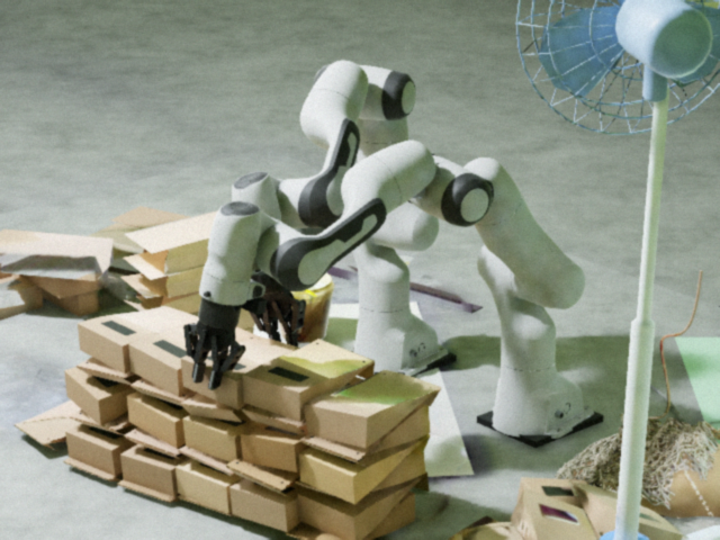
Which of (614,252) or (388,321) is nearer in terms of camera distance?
(388,321)

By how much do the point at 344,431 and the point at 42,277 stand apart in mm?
1428

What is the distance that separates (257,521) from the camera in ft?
13.895

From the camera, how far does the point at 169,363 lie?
430.1cm

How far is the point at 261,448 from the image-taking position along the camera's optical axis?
13.754 ft

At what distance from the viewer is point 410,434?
4189 millimetres

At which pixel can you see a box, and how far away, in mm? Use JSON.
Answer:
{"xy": [370, 419], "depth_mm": 4060}

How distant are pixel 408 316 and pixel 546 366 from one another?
1.459 feet

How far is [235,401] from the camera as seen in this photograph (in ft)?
13.793

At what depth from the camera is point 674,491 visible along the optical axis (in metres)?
4.334

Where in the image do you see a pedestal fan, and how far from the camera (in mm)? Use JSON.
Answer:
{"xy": [572, 38], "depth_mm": 3795}

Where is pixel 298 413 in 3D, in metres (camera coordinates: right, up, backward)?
(-0.111, -0.260, -4.134)

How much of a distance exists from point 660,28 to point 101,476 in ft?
4.943

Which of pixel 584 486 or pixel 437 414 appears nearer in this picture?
pixel 584 486

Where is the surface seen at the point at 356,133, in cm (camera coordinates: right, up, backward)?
(-0.8, 27.0, -449.3)

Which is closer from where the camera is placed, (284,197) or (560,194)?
(284,197)

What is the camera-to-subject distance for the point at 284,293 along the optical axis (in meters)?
4.378

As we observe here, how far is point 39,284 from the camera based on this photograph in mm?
5314

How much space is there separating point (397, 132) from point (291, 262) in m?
0.785
